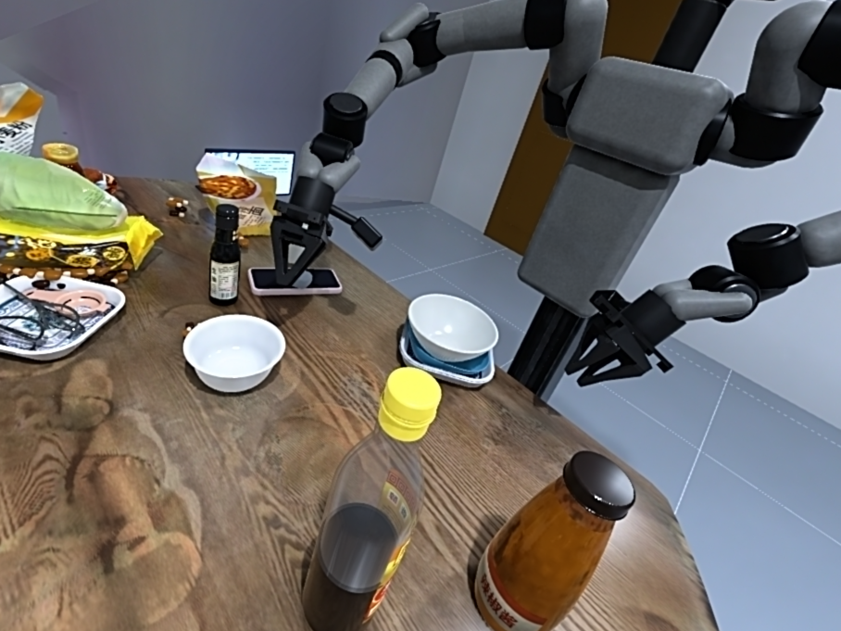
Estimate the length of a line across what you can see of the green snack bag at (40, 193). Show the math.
True span ~ 9.9 cm
Edge pixels: (34, 225), (47, 160)
Apparent span = sqrt((47 - 34)**2 + (225 - 160)**2) = 66 px
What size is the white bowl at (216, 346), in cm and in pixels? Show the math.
True span ~ 11.2 cm
Edge pixels: (198, 375), (271, 323)
Apparent span = sqrt((271 - 198)**2 + (375 - 323)**2) = 90 px
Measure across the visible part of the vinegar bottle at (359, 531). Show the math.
True span ~ 6.0 cm
Edge pixels: (322, 518), (405, 548)
Apparent span = sqrt((405 - 322)**2 + (548 - 518)**2) = 88 px
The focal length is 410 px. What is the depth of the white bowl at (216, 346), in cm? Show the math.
Distance = focal length * true span / apparent span = 410 * 11.2 / 90 = 51.0 cm
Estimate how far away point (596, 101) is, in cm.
64.5
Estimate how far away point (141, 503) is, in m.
0.38
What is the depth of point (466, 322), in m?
0.69
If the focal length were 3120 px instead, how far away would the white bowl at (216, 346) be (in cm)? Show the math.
Distance = focal length * true span / apparent span = 3120 * 11.2 / 90 = 388.3 cm
